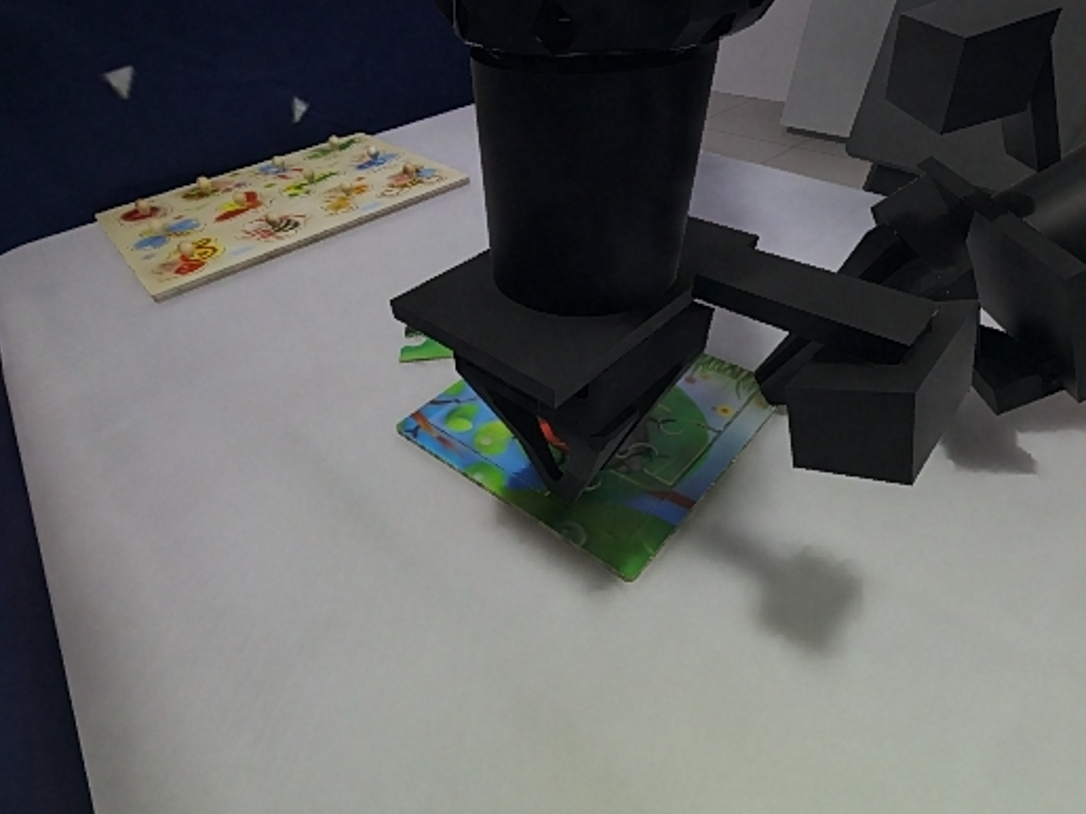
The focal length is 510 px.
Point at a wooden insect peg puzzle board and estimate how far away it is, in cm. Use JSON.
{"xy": [125, 235], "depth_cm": 46.3}
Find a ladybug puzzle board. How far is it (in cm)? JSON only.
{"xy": [602, 521], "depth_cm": 22.5}
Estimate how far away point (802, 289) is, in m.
0.117
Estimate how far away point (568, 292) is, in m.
0.136
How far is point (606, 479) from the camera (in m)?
0.240
